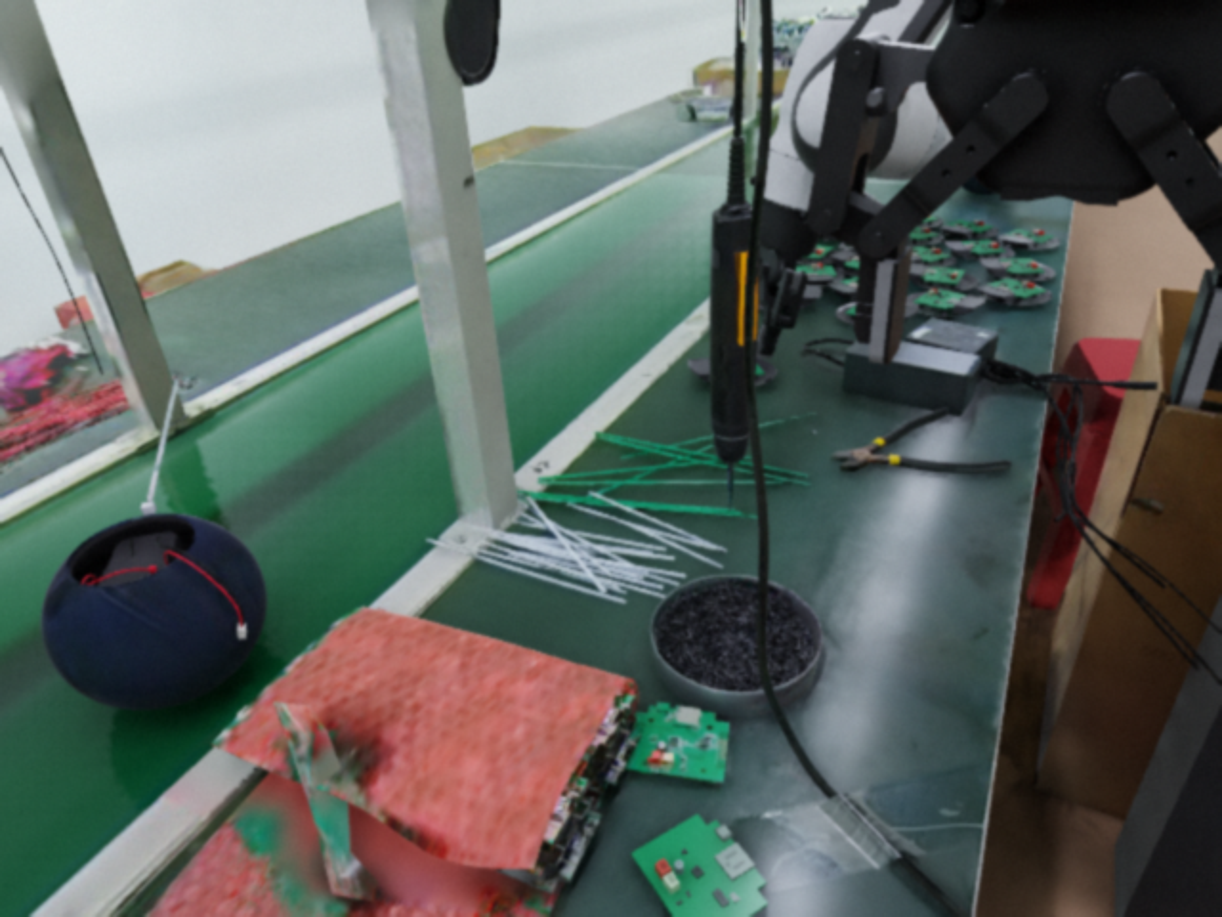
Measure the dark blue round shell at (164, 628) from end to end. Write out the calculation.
Actual size ≈ 13.2 cm
Endpoints: (102, 529), (205, 693)
Apparent size = √((205 − 102)² + (693 − 529)²) = 194 px
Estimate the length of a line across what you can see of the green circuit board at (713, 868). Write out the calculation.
Actual size ≈ 5.0 cm
Endpoints: (662, 903), (742, 850)
Apparent size = √((742 − 662)² + (903 − 850)²) = 96 px
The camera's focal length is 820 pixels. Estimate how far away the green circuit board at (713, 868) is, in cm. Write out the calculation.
Distance from the camera = focal length × actual size / apparent size = 820 × 5.0 / 96 = 42.7 cm
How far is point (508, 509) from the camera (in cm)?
71.7
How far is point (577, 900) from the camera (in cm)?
42.7
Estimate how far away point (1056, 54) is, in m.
0.23
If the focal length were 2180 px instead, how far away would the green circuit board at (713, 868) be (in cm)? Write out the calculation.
Distance from the camera = focal length × actual size / apparent size = 2180 × 5.0 / 96 = 113.5 cm
